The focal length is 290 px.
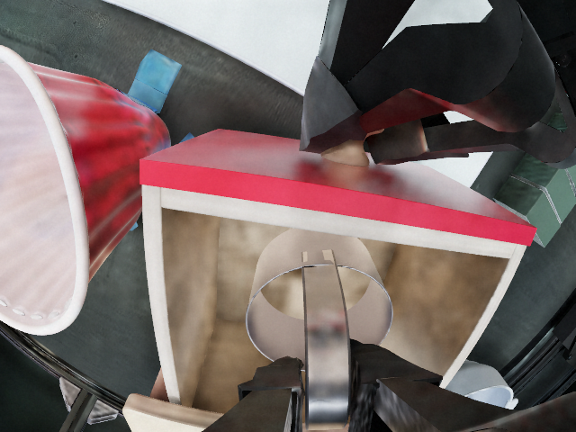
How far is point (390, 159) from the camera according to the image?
10.6 cm

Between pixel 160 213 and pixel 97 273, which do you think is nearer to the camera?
pixel 160 213

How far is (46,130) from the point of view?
0.379ft

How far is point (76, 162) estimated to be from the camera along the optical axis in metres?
0.060

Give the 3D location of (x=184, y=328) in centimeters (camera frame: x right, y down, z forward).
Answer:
(-4.0, 4.3, 10.2)

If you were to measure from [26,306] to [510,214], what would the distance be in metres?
0.176

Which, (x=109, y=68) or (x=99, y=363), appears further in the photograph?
(x=99, y=363)

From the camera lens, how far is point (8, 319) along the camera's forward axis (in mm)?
69

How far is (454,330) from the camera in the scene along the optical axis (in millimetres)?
95

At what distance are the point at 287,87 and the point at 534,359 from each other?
1.281 feet

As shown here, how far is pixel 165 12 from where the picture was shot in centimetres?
12.5

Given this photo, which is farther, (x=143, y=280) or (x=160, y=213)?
(x=143, y=280)

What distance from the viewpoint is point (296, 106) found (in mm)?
151

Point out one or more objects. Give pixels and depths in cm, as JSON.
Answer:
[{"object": "metal cookie cutter", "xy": [324, 319], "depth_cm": 7.4}]

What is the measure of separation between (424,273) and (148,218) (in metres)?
0.119

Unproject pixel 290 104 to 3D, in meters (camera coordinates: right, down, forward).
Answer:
(0.001, -0.060, 0.150)

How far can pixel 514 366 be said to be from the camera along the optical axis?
24.3cm

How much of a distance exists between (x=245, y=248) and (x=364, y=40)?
0.423 ft
